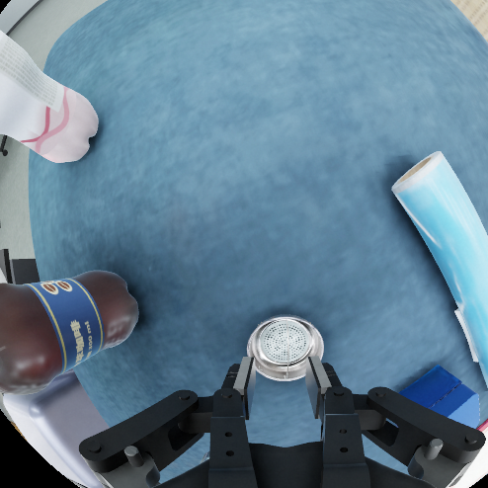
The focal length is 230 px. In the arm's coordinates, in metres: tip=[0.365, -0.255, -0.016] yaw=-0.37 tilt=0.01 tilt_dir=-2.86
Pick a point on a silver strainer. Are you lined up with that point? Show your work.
Silver strainer: pixel (273, 349)
Spot straight below the gripper: (280, 349)
Gap right in the image: about -0.004 m
Gap up in the image: about 0.000 m
Image right, in the arm's axes = (cos(yaw), sin(yaw)) = (cos(-0.37), sin(-0.37)) = (0.932, -0.362)
Image up, in the arm's axes = (-sin(yaw), cos(yaw)) = (0.362, 0.932)
Move = gap right * image right + gap up * image up = -0.004 * (0.932, -0.362) + 0.000 * (0.362, 0.932) = (-0.004, 0.001) m
New position = tip + move = (0.365, -0.255) + (-0.004, 0.001) = (0.361, -0.254) m
Distance to move = sqrt((-0.004)^2 + 0.001^2) = 0.004 m
Lined up (within 0.02 m)? 0.004 < 0.02, so yes
